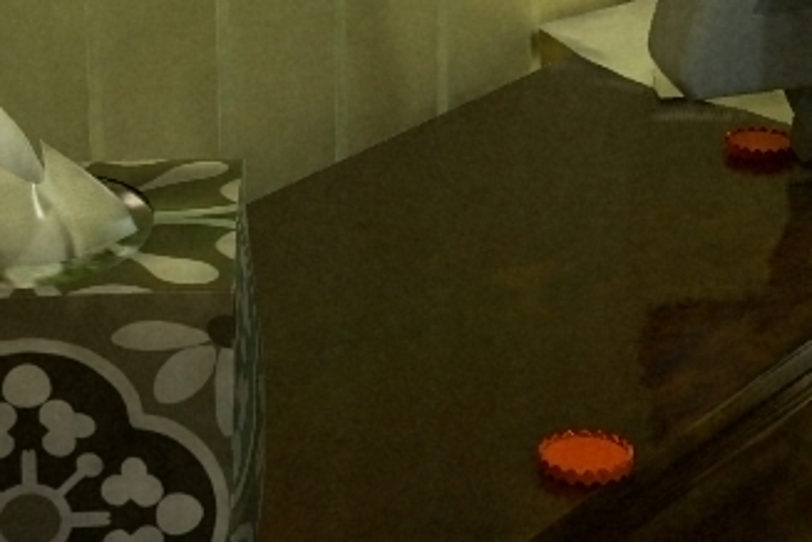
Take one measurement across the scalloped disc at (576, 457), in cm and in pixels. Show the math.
Physical size ≈ 3.2 cm
Edge pixels: (539, 457), (633, 457)
Size in pixels = 633 - 539 = 94 px
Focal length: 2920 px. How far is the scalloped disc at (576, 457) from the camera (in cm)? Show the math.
Distance = focal length × physical size / size in pixels = 2920 × 3.2 / 94 = 99.4 cm
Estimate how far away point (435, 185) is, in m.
1.251
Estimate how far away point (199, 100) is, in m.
1.224
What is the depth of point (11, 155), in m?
0.808
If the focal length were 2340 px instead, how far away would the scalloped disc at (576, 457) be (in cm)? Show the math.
Distance = focal length × physical size / size in pixels = 2340 × 3.2 / 94 = 79.7 cm
